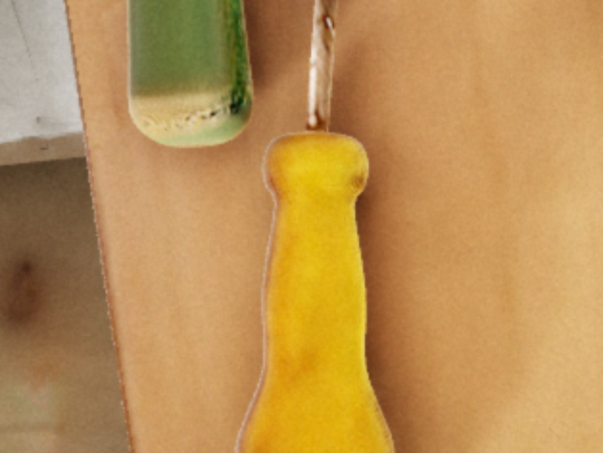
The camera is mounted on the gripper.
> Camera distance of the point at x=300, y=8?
About 13.6 centimetres.
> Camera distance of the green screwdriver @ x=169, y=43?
About 11.6 centimetres.
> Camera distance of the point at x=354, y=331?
About 12.0 centimetres.
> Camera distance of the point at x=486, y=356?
About 13.6 centimetres.
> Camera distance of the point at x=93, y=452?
About 91.3 centimetres.
